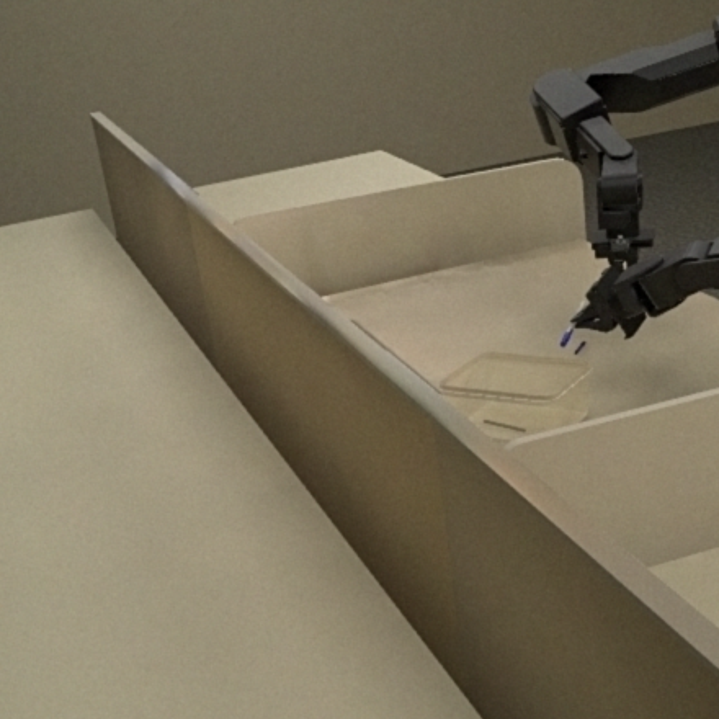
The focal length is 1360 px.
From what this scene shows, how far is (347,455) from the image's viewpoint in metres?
1.962

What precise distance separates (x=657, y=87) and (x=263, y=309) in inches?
32.09

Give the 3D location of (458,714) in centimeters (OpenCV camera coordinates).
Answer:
(10.5, 37.7, 141.4)

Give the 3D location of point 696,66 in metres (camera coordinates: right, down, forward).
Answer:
(0.592, -0.509, 2.453)

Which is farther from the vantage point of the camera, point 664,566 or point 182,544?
point 182,544

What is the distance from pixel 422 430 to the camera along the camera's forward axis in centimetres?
157.3

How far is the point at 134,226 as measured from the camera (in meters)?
3.710

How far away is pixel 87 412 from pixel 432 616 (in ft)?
3.190

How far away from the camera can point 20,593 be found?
5.972ft

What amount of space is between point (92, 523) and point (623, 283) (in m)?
0.873

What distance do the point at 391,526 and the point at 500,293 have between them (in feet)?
3.514

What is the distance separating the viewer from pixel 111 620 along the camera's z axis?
67.56 inches

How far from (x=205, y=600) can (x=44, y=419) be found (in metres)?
0.839

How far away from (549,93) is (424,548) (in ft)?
3.637

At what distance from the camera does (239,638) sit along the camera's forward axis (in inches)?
64.14

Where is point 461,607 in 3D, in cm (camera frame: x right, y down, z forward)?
(12.0, 29.1, 158.1)

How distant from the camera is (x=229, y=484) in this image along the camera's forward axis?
2.071 m

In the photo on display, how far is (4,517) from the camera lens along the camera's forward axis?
6.794 feet

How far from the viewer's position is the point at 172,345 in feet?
9.069
